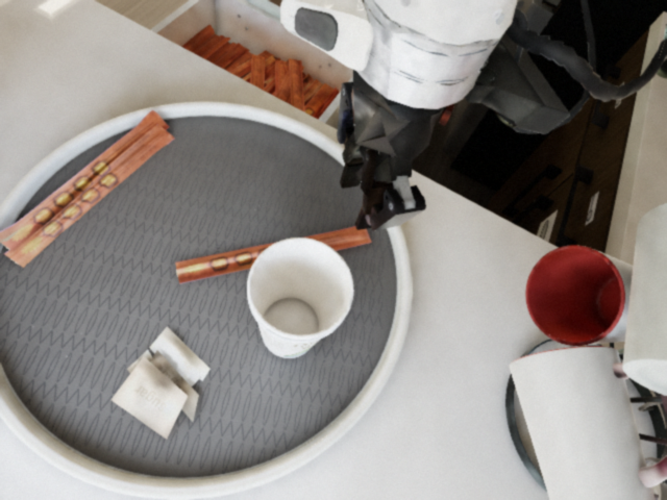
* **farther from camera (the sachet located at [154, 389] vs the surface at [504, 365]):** the surface at [504, 365]
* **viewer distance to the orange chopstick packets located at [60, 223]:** 451 mm
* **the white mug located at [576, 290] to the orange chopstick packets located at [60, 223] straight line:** 551 mm
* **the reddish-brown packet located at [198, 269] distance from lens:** 454 mm
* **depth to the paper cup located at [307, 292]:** 430 mm
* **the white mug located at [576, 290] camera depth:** 440 mm
